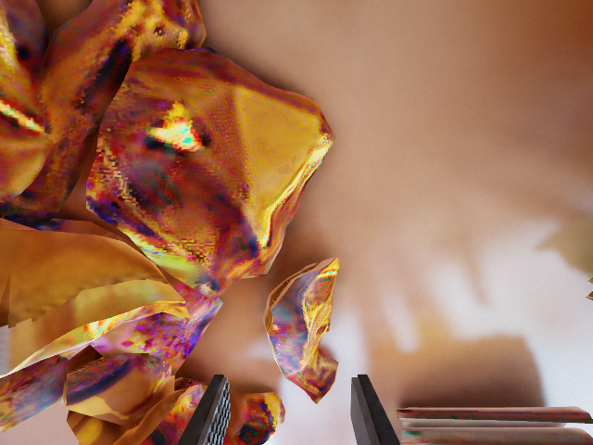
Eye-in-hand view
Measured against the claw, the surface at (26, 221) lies left.
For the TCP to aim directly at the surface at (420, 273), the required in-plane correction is 3in right and 2in up.
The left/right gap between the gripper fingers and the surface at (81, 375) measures 5in left.
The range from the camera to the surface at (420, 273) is 6in.
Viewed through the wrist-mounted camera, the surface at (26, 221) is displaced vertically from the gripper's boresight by 3in up.
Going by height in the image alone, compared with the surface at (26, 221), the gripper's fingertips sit lower.
